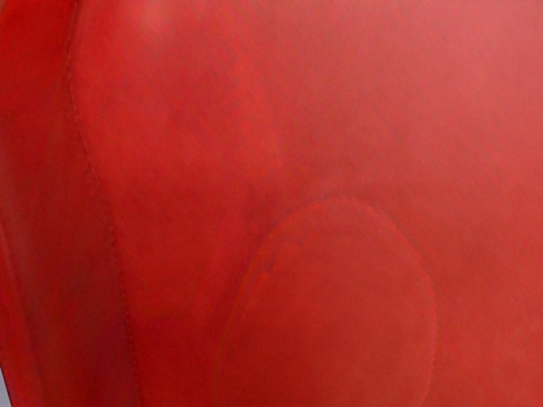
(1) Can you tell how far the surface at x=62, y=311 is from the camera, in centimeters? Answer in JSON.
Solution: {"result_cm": 13.8}
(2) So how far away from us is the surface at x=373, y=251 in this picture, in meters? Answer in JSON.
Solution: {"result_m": 0.142}
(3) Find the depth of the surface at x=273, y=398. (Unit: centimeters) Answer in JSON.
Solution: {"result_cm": 15.1}
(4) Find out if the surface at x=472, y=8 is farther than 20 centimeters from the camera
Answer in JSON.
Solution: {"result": false}
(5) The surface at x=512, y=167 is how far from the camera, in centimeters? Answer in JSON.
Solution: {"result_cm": 13.7}
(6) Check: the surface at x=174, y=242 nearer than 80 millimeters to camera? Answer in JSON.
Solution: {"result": false}
